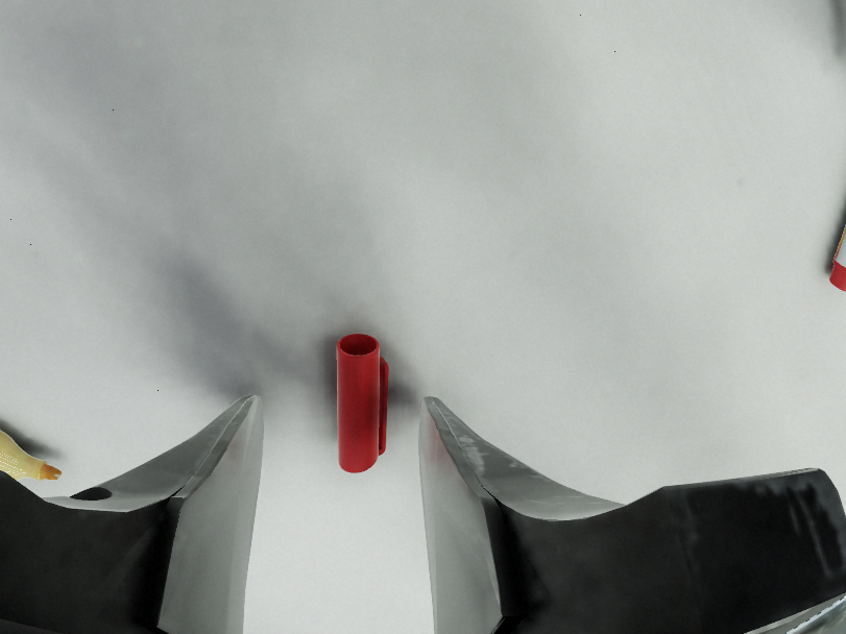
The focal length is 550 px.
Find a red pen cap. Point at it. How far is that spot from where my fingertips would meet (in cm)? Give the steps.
Where the fingertips would meet: pixel (338, 392), depth ~ 14.3 cm
Red pen cap: pixel (366, 437), depth ~ 14.9 cm
Forward = object depth - fingertip depth = 14.9 - 14.3 = 0.6 cm
Right of the fingertips ~ 0.7 cm
Down from the fingertips ~ 1.3 cm
Distance = sqrt(forward**2 + right**2 + down**2) = sqrt(0.6**2 + 0.7**2 + 1.3**2) = 1.6 cm
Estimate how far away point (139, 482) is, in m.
0.08
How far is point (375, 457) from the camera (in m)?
0.16
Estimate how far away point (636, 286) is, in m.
0.14
